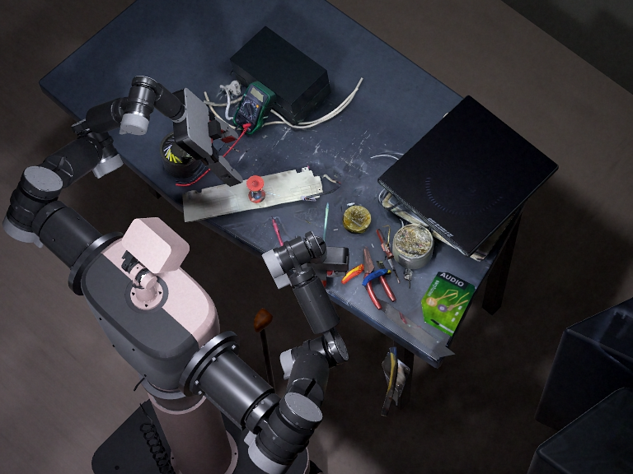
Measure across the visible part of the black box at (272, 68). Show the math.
Real size ≈ 25.4 cm
Edge pixels: (243, 46), (319, 104)
Size in the image = √((319 - 243)² + (104 - 46)²) = 96 px
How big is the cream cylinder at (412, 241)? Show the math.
Real size ≈ 11.4 cm
Edge pixels: (412, 223), (412, 269)
Size in the image = 269 - 223 = 46 px
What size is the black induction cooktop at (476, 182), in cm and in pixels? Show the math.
Real size ≈ 30.9 cm
Edge pixels: (426, 132), (510, 216)
Size in the image = √((510 - 426)² + (216 - 132)²) = 119 px
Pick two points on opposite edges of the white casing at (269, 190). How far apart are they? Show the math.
Real size ≈ 39.7 cm
Edge pixels: (183, 205), (334, 180)
Size in the image = √((334 - 183)² + (205 - 180)²) = 153 px
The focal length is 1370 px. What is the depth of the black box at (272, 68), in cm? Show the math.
Distance = focal length × real size / size in the image = 1370 × 25.4 / 96 = 362.5 cm
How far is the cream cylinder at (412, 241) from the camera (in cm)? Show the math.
Distance = focal length × real size / size in the image = 1370 × 11.4 / 46 = 339.5 cm
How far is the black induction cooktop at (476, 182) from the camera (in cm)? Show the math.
Distance = focal length × real size / size in the image = 1370 × 30.9 / 119 = 355.7 cm
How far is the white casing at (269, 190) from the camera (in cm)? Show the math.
Distance = focal length × real size / size in the image = 1370 × 39.7 / 153 = 355.5 cm
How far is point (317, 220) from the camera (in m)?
3.525
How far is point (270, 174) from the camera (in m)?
3.589
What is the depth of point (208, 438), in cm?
353.3
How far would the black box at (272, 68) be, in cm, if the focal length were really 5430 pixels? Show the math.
Distance = focal length × real size / size in the image = 5430 × 25.4 / 96 = 1436.7 cm
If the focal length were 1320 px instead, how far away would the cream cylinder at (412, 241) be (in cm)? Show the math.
Distance = focal length × real size / size in the image = 1320 × 11.4 / 46 = 327.1 cm
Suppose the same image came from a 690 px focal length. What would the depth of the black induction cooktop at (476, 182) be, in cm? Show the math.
Distance = focal length × real size / size in the image = 690 × 30.9 / 119 = 179.2 cm
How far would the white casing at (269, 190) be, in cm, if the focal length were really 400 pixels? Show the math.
Distance = focal length × real size / size in the image = 400 × 39.7 / 153 = 103.8 cm
